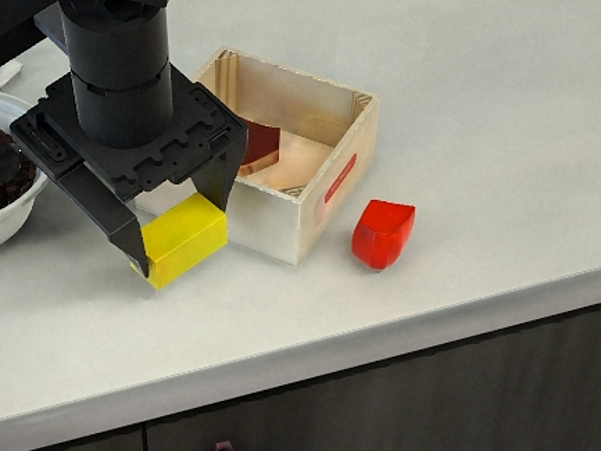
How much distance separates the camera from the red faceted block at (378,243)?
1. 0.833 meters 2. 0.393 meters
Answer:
1. 0.833 meters
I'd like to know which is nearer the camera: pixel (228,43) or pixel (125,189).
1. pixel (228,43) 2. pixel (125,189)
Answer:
2. pixel (125,189)
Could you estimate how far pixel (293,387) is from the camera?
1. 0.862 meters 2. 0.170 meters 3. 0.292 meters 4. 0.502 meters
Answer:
1. 0.862 meters
